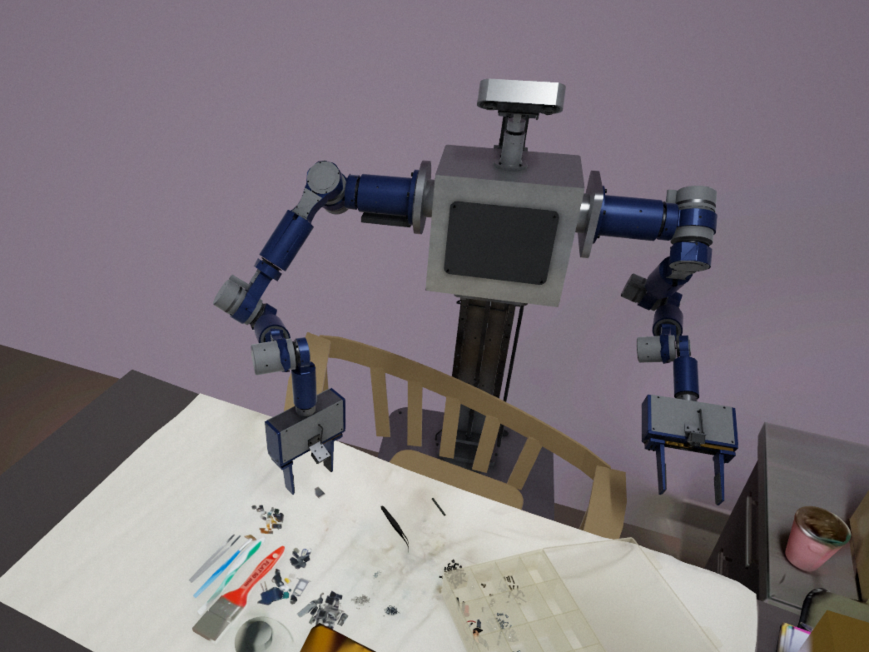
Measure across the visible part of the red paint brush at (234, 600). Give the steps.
True span: about 20.6 cm
Edges: (203, 637), (283, 545)
Span in pixels = sqrt((283 - 203)^2 + (637 - 545)^2) = 122 px
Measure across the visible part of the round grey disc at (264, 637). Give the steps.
True span: about 8.2 cm
Edges: (234, 637), (285, 637)
Span in pixels = 285 - 234 = 51 px
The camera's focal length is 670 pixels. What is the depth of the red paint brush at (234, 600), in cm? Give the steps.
Distance = focal length * true span / span in pixels = 670 * 20.6 / 122 = 113.1 cm
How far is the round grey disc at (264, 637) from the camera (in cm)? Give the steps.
Distance = focal length * true span / span in pixels = 670 * 8.2 / 51 = 107.7 cm
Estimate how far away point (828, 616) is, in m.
0.872
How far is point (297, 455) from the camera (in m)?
1.246
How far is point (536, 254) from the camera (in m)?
1.338
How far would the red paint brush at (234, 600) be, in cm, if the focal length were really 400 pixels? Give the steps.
Distance = focal length * true span / span in pixels = 400 * 20.6 / 122 = 67.5 cm
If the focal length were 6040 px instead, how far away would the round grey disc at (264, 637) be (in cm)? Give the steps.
Distance = focal length * true span / span in pixels = 6040 * 8.2 / 51 = 971.1 cm
